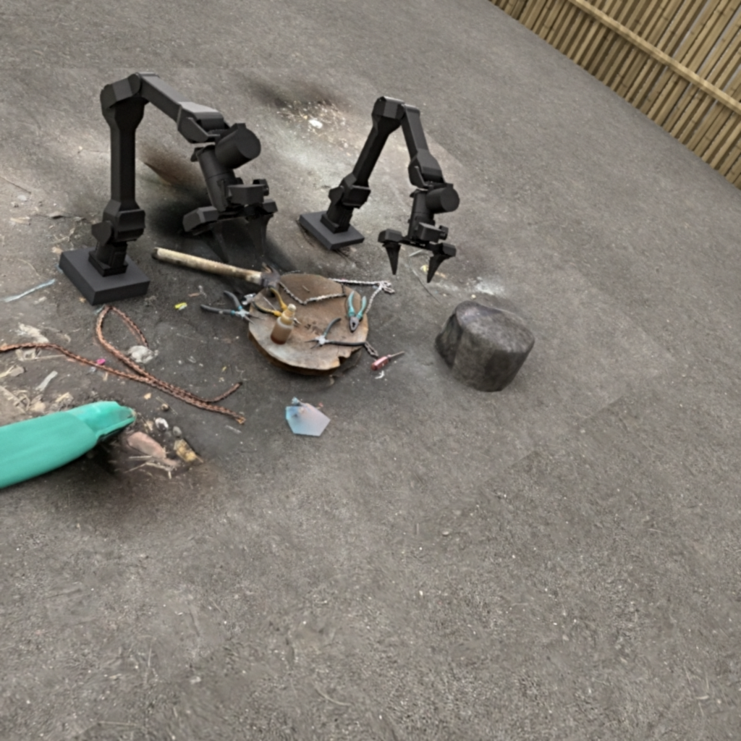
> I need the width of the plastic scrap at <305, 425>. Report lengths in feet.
0.3 feet
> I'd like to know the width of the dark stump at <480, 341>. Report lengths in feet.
0.8 feet
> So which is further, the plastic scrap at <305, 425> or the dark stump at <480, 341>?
The dark stump
